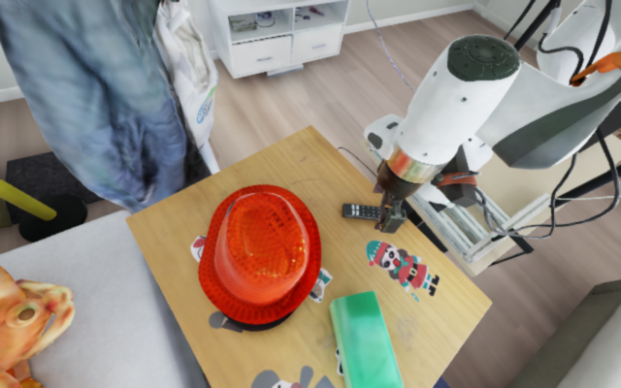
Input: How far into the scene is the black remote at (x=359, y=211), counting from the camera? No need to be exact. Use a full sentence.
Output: The camera is separated from the black remote at (x=359, y=211) by 57 cm.
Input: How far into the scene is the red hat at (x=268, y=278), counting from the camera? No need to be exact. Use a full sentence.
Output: The camera is separated from the red hat at (x=268, y=278) by 35 cm.
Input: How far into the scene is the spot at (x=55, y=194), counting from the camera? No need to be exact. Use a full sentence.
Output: The camera is separated from the spot at (x=55, y=194) by 147 cm.
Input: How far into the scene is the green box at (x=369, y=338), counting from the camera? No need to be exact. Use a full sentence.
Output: The camera is separated from the green box at (x=369, y=338) by 38 cm.
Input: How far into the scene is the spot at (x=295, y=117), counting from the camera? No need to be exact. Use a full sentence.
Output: The camera is separated from the spot at (x=295, y=117) by 206 cm.
